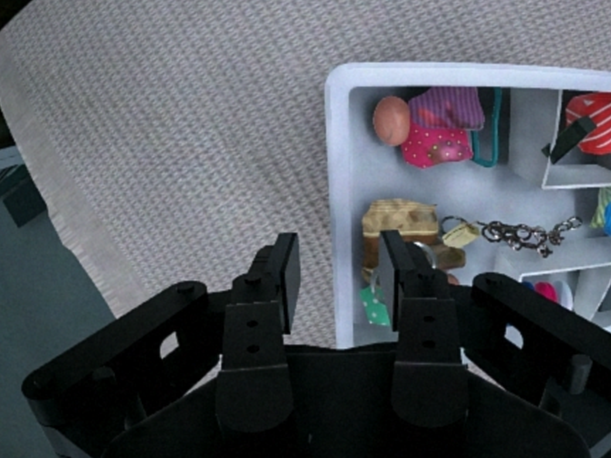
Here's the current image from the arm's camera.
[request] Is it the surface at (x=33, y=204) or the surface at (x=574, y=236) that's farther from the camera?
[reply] the surface at (x=33, y=204)
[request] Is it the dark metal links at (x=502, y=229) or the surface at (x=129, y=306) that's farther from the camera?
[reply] the surface at (x=129, y=306)
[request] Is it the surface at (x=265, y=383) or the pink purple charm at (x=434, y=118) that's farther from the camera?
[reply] the pink purple charm at (x=434, y=118)
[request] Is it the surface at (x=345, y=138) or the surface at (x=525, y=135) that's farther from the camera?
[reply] the surface at (x=525, y=135)
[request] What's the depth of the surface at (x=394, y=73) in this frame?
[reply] about 129 millimetres
